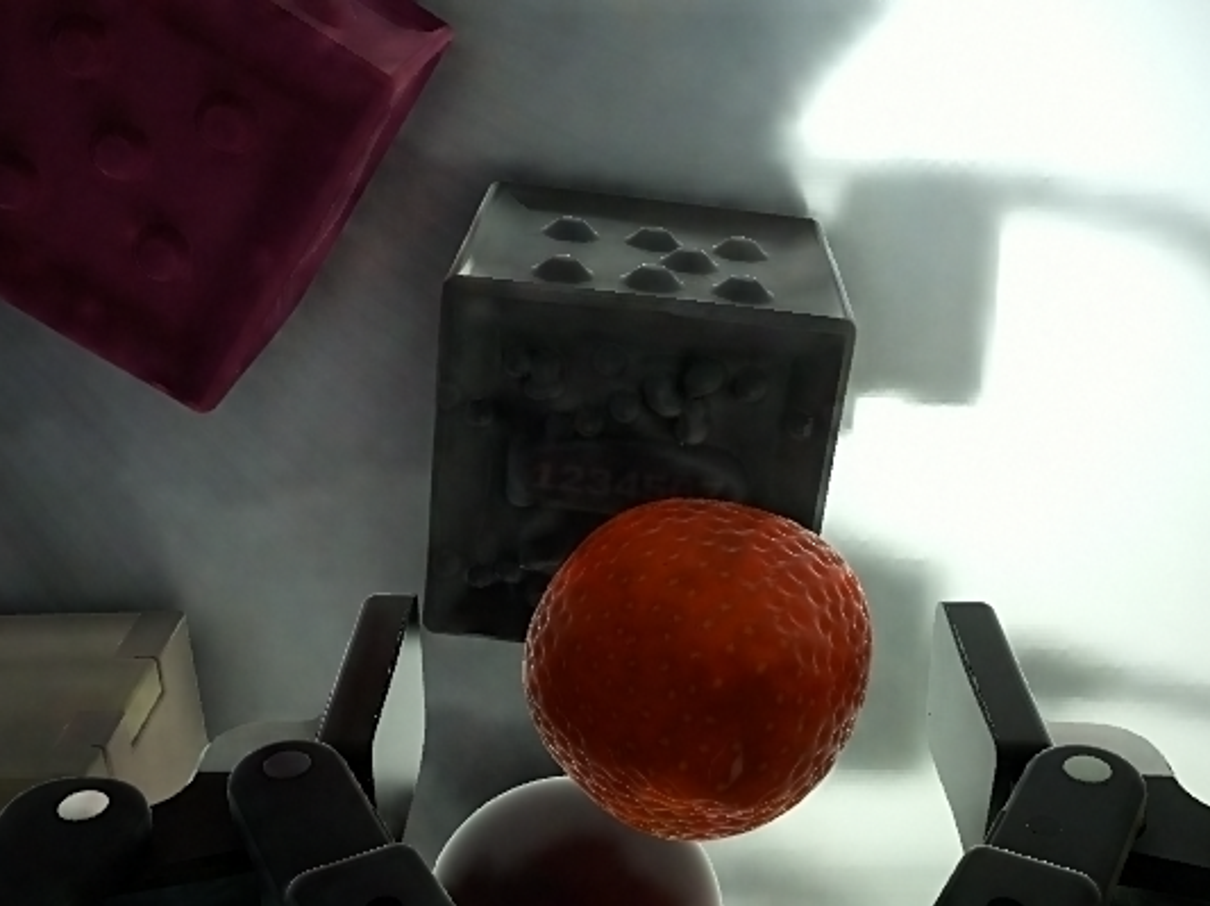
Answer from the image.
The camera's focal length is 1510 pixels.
- Check whether the small orange fruit at pixel x=632, y=639 measures more than 6 centimetres from side to side. Reply YES or NO.
- NO
